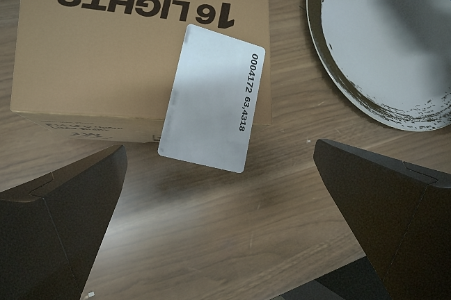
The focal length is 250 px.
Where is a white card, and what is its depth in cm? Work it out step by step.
Location: (231, 87)
Endpoints: (199, 164), (228, 36)
Size in the image = sqrt((228 - 199)^2 + (164 - 36)^2) = 131 px
Actual size ≈ 8.5 cm
Distance from the camera = focal length * actual size / size in the image = 250 * 8.5 / 131 = 16.2 cm
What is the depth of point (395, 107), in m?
0.288
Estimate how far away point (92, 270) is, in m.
0.212
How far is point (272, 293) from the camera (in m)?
0.242
